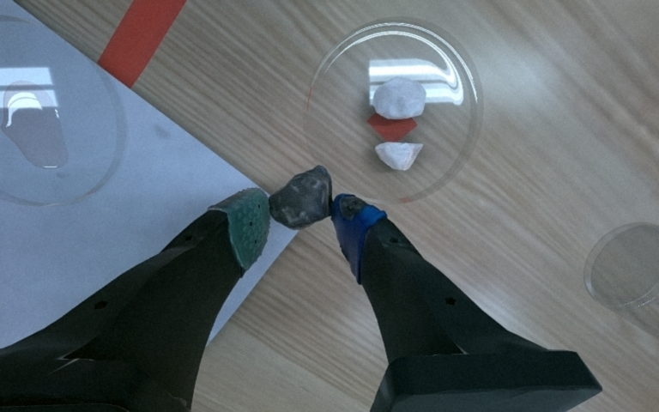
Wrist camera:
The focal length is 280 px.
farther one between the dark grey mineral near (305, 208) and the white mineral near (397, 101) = the white mineral
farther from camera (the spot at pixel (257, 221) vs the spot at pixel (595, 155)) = the spot at pixel (595, 155)
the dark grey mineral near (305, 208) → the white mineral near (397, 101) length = 7 centimeters
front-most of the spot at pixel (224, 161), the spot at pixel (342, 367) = the spot at pixel (224, 161)
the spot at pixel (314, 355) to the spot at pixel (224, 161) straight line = 14 centimeters
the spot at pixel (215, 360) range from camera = 19 centimeters
